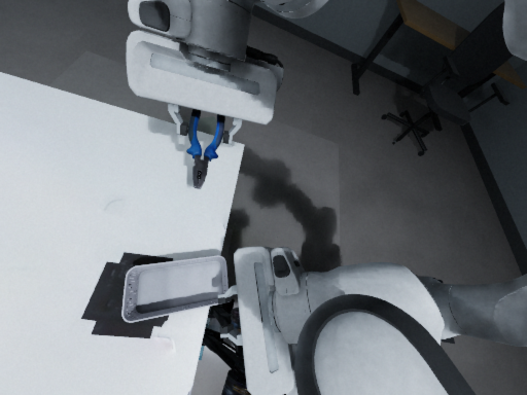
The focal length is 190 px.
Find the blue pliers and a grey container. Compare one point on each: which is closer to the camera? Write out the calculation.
Blue pliers: pixel (200, 165), depth ≈ 28.7 cm
Grey container: pixel (196, 285), depth ≈ 39.0 cm
Compare the depths: 28.7 < 39.0
Closer: blue pliers
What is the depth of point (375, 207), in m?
1.647
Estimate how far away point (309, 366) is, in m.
0.127
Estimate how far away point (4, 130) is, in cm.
40.2
